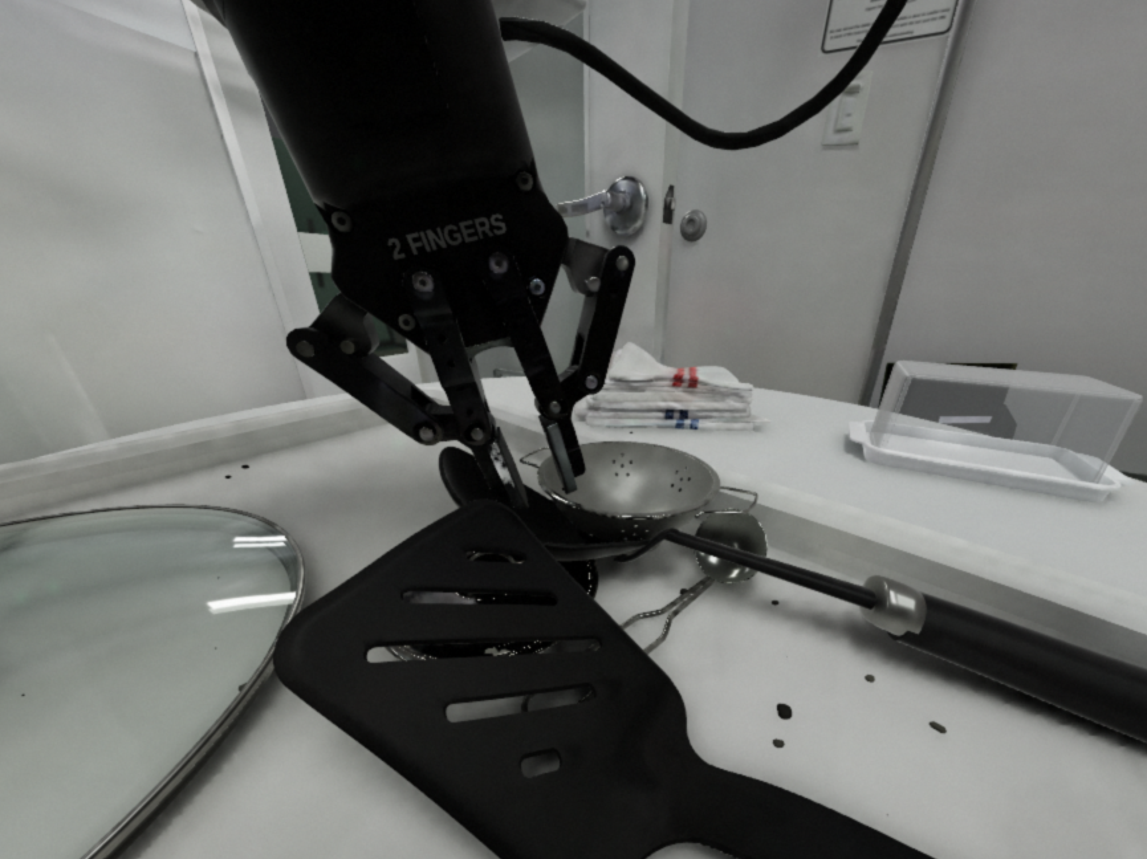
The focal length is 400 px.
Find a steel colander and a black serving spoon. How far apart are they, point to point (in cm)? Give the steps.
Steel colander: at (653, 473), depth ~ 25.6 cm
Black serving spoon: at (963, 636), depth ~ 13.6 cm
Difference across the image ~ 11.1 cm
Depth difference = 25.6 - 13.6 = 12.0 cm
Total distance = sqrt(difference across the image**2 + depth difference**2) = sqrt(11.1**2 + 12.0**2) = 16.3 cm
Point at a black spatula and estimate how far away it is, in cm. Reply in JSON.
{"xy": [666, 796], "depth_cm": 10.9}
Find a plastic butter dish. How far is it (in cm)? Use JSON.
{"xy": [930, 467], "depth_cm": 32.3}
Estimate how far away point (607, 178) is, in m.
0.72
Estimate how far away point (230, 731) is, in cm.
12.5
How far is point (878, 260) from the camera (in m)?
0.80
